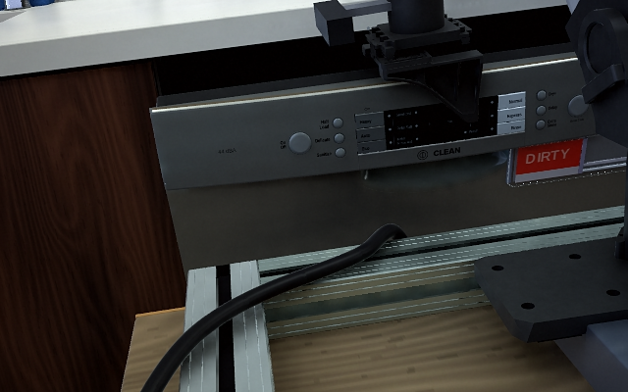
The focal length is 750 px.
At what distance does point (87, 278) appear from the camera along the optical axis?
38.96 inches

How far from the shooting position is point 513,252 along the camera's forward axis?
392mm

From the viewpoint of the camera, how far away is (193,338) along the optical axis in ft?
1.11

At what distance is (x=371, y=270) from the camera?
1.309ft

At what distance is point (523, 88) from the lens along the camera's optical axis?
2.577ft

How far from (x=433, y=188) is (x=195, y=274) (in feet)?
1.55

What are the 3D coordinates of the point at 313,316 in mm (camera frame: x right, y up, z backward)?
(0, -64, -399)

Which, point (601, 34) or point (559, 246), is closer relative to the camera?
point (601, 34)

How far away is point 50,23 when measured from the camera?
1053 millimetres

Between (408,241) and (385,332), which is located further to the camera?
(408,241)

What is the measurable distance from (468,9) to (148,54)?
392mm

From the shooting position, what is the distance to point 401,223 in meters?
0.86

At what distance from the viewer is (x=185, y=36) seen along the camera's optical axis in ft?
2.94

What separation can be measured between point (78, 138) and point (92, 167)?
1.55 inches

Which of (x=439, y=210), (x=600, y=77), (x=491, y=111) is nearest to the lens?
(x=600, y=77)

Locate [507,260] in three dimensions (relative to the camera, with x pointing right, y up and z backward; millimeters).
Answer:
(99, -33, -384)

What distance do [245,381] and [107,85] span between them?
66.8 centimetres

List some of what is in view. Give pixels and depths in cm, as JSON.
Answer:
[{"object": "dirty sign", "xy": [537, 170], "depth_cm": 83.8}, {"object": "black cable", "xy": [159, 376], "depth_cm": 31.6}]
